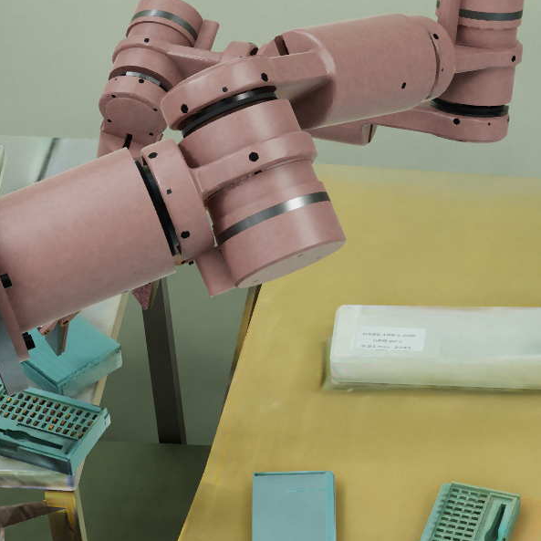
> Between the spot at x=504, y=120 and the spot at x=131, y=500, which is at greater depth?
spot at x=131, y=500
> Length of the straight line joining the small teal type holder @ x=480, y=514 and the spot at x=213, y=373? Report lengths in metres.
0.93
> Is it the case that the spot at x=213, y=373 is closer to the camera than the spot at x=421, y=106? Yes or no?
No.
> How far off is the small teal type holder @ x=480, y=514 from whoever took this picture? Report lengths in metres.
3.23
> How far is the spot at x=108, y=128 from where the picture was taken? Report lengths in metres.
2.91
